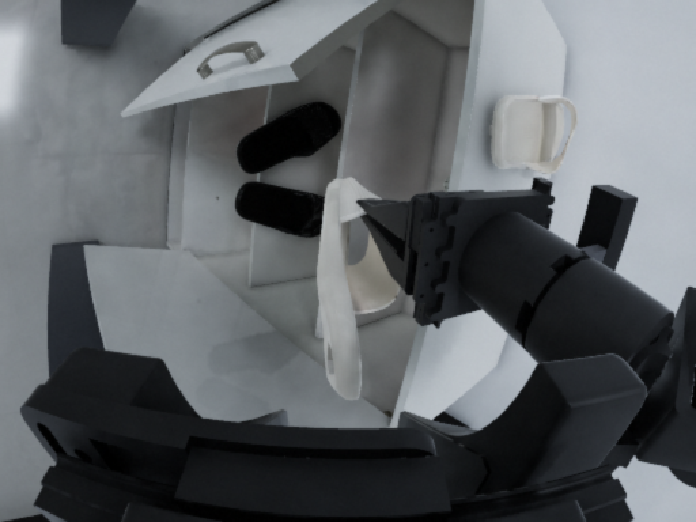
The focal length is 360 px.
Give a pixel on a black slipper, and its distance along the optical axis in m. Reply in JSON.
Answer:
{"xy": [287, 133], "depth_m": 0.689}

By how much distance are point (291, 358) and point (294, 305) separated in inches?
8.91

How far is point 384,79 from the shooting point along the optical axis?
0.513m

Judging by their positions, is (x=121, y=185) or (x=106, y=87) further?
(x=121, y=185)

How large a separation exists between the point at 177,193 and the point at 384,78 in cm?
70.5

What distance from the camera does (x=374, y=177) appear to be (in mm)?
570

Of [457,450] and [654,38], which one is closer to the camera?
[457,450]

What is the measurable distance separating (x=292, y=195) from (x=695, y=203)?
2.482ft

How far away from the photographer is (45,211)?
68.5 cm

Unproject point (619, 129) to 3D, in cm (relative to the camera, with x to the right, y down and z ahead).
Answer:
(42.9, -20.8, 42.0)

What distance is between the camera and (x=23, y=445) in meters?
0.722

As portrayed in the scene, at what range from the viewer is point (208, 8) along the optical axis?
2.620 ft

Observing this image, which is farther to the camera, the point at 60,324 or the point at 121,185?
the point at 121,185

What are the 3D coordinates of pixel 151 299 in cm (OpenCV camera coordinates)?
(-33.0, 6.5, 53.2)

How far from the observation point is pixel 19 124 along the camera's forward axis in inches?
22.18

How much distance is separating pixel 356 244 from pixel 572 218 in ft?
1.210

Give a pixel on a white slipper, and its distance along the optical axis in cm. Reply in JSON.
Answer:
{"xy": [343, 355], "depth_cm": 16.0}

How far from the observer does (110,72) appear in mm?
691

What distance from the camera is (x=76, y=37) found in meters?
0.540
